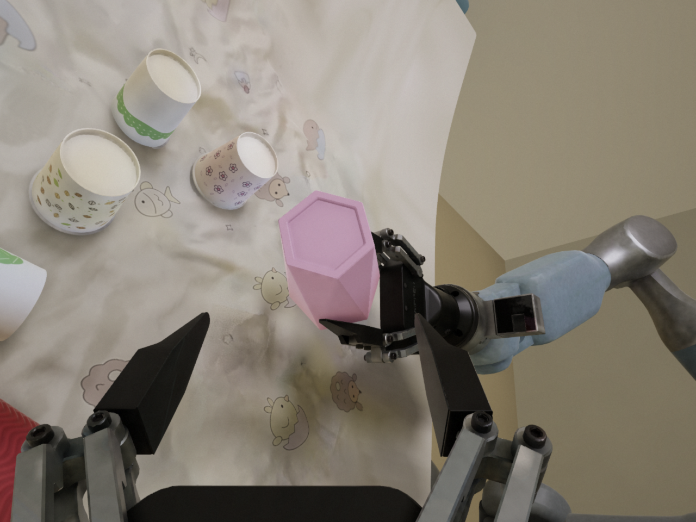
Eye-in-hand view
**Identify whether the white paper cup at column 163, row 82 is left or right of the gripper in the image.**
left

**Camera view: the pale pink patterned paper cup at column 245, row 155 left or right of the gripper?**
left

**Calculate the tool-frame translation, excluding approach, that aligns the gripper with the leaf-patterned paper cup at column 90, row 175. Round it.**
17 centimeters to the left, 3 centimeters up

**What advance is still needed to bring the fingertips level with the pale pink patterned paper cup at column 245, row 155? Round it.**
26 centimeters

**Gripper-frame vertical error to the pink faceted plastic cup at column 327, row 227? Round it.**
2 centimeters up

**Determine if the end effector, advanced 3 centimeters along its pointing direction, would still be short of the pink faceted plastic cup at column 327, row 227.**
yes

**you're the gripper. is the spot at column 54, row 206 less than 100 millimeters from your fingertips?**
no

